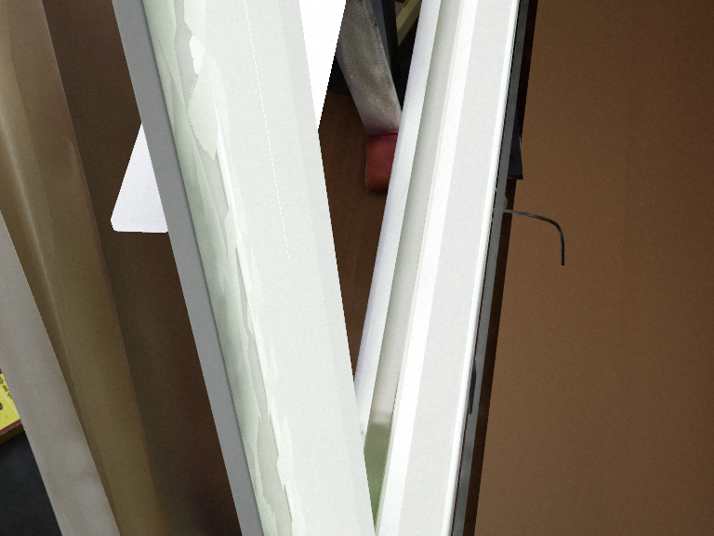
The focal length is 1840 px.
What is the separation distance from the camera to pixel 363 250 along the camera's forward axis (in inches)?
133.89

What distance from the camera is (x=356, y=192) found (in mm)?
3498

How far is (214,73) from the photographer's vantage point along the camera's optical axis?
1065mm

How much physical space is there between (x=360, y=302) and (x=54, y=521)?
0.945 meters

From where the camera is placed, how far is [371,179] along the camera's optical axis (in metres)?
3.480

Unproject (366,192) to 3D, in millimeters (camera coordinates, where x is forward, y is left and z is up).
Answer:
(3495, -19, 144)

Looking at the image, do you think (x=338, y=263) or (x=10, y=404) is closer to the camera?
(x=10, y=404)

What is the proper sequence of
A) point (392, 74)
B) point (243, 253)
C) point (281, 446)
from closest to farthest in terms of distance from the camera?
point (243, 253)
point (281, 446)
point (392, 74)

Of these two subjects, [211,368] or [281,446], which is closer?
[211,368]

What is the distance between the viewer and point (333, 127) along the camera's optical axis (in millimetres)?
3616

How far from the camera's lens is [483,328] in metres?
3.068

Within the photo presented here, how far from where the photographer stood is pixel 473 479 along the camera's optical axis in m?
3.055

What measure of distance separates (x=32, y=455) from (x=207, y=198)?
5.285ft

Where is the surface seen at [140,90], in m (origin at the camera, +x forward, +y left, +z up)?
(0.956, 0.113, 0.092)

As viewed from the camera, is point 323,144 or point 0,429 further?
point 323,144

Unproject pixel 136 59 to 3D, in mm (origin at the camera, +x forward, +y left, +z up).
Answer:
(939, 113, 107)

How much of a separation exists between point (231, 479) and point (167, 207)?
10.69 inches

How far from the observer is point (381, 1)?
348.5 cm

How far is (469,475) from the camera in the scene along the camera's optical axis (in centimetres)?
288.2

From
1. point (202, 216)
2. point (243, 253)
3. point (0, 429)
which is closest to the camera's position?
point (202, 216)

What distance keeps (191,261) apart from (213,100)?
94 mm

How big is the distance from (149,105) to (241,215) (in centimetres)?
20.2

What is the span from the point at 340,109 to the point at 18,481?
1.312m
